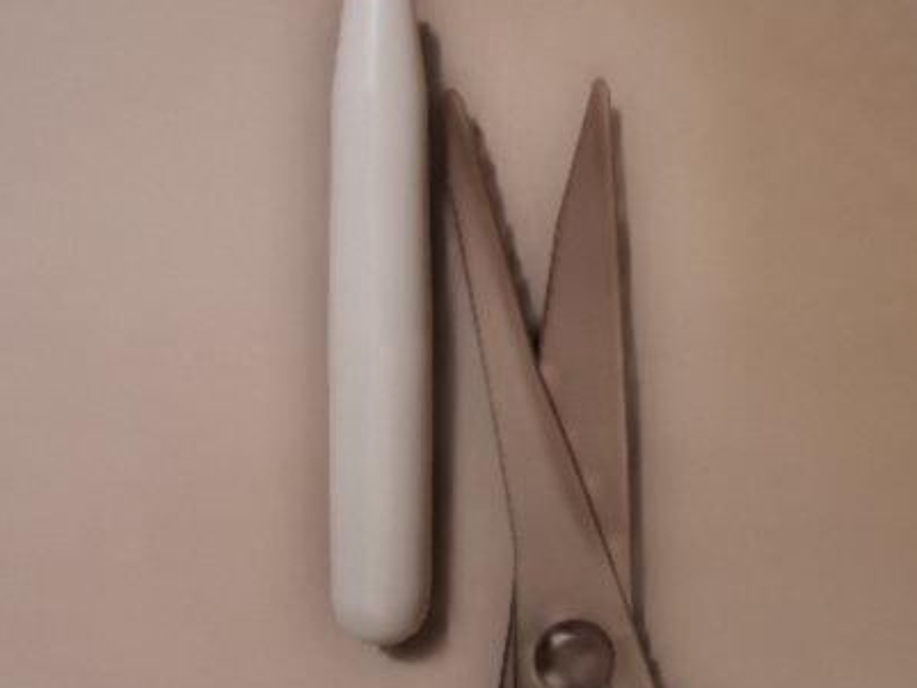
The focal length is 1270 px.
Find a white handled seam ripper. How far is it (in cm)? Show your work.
Pixel: (360, 460)
Endpoints: (329, 213), (429, 213)
Span in pixels = 429 − 329 = 100 px
Physical span ≈ 1.0 cm
Depth = focal length × physical span / span in pixels = 1270 × 1.0 / 100 = 12.7 cm
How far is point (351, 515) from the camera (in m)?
0.132
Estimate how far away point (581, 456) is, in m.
0.136
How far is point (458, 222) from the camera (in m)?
0.131
